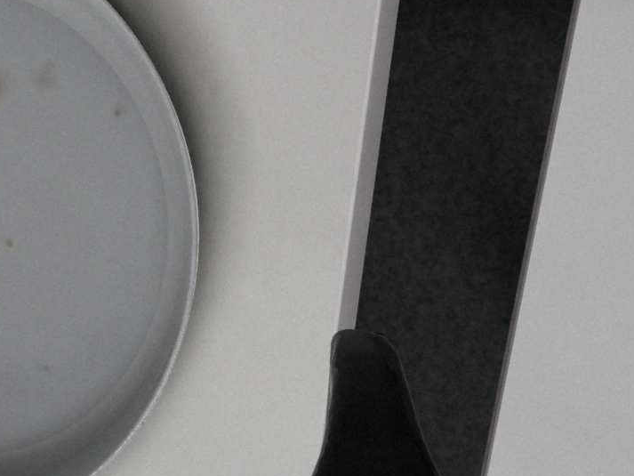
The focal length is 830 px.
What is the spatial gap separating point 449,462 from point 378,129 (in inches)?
32.10

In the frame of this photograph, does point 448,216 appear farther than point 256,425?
Yes

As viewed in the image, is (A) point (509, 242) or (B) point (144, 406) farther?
(A) point (509, 242)

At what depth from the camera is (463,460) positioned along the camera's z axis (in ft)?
3.275

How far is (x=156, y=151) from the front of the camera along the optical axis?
0.243 meters

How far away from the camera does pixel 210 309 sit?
0.812 ft

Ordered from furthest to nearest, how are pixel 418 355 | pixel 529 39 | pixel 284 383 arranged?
pixel 418 355
pixel 529 39
pixel 284 383

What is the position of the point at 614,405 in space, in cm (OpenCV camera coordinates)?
(7.9, 4.4, 22.6)

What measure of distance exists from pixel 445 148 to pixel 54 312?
2.494 ft

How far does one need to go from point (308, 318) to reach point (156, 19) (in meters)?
0.100

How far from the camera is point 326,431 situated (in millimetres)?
89

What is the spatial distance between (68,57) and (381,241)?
0.767 m

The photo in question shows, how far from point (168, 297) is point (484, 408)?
0.799m

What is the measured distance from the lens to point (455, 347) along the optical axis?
0.988 meters

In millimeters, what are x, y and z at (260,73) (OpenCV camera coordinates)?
(-16, -48, 237)

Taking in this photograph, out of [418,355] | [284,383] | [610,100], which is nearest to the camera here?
[610,100]

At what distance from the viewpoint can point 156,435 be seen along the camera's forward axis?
0.838 feet

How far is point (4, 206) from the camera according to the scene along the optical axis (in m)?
0.257

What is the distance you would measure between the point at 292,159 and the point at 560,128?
0.073 meters

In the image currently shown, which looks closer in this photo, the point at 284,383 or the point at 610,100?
the point at 610,100

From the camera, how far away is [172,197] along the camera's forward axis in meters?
0.243

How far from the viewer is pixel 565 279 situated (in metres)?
0.226

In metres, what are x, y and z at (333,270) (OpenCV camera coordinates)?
(0.005, 0.009, 0.238)
